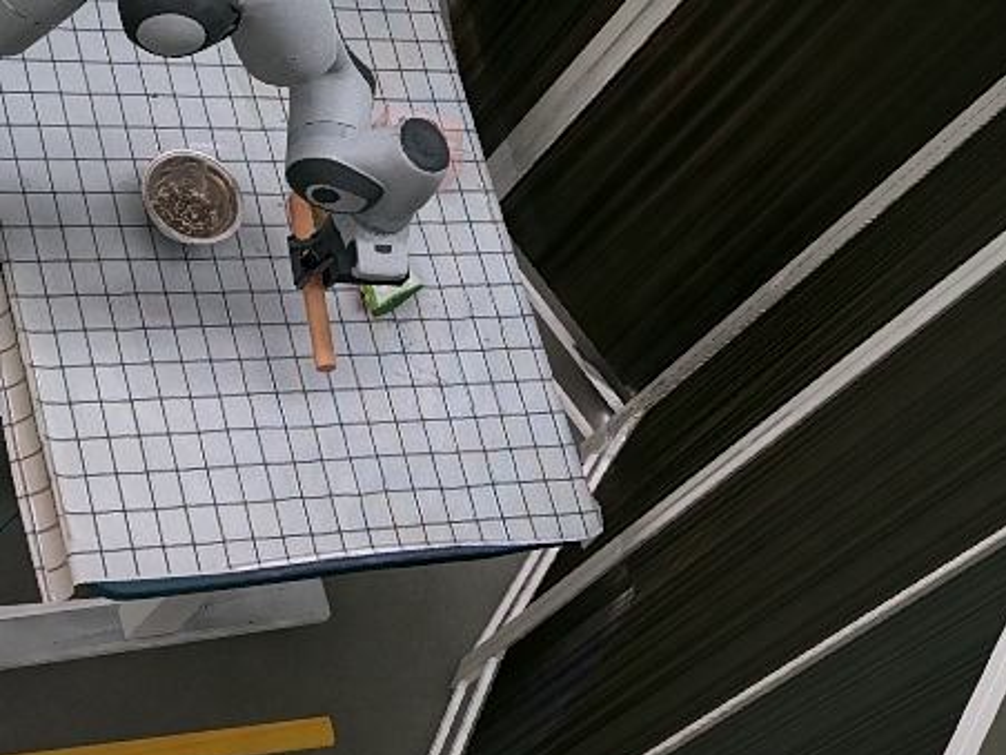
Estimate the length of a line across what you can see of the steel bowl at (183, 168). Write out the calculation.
Actual span: about 13.1 cm
Opposite edges: (142, 197), (242, 197)
Span in the image = 242 - 142 = 100 px
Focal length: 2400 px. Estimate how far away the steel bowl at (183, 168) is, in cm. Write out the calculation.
Distance from the camera = focal length * actual span / span in the image = 2400 * 13.1 / 100 = 314.4 cm
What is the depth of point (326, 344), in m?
2.935
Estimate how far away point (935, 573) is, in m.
2.326
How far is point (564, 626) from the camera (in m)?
3.422
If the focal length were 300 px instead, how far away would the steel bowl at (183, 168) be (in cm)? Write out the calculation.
Distance from the camera = focal length * actual span / span in the image = 300 * 13.1 / 100 = 39.3 cm
